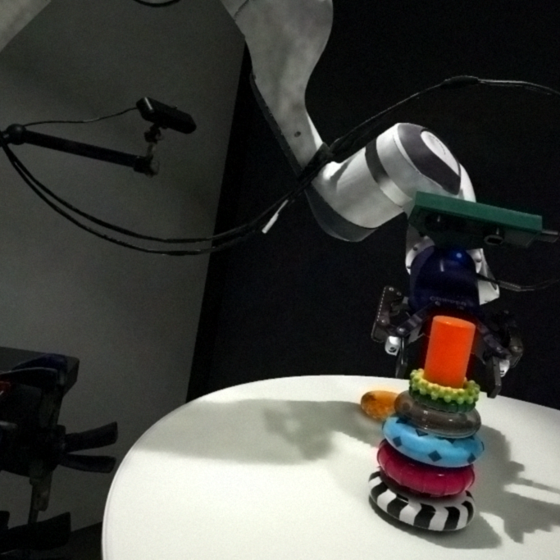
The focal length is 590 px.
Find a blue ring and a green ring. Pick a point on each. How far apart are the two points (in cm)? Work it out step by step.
Blue ring: at (436, 456), depth: about 53.2 cm
Green ring: at (427, 387), depth: about 55.4 cm
Gap in the image plane: about 5.7 cm
Depth gap = 55.4 - 53.2 = 2.2 cm
Total distance = sqrt(gap in the image plane^2 + depth gap^2) = sqrt(5.7^2 + 2.2^2) = 6.1 cm
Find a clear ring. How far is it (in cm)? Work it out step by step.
Pixel: (408, 414)
Edge pixels: (394, 405), (479, 428)
Size in the image = sqrt((479 - 394)^2 + (428 - 405)^2) = 88 px
Physical size: about 8.0 cm
Distance = focal length * physical size / size in the image = 590 * 8.0 / 88 = 53.6 cm
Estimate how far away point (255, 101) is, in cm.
237.7
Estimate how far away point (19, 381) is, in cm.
77.0
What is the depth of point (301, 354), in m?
2.14
